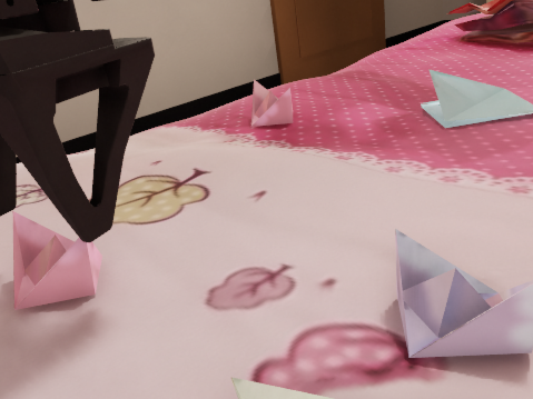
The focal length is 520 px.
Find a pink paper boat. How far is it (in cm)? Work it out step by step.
Location: (38, 275)
Endpoints: (13, 260), (102, 259)
Span in the image = √((102 - 13)² + (260 - 259)²) = 89 px
Physical span ≈ 4.0 cm
Depth = focal length · physical span / span in the image = 520 · 4.0 / 89 = 23.4 cm
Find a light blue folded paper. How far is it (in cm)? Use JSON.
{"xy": [477, 103], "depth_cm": 42.6}
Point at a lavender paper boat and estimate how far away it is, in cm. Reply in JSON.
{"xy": [447, 328], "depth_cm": 17.8}
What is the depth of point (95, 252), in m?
0.247
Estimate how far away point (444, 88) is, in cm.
43.0
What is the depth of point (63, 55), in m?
0.164
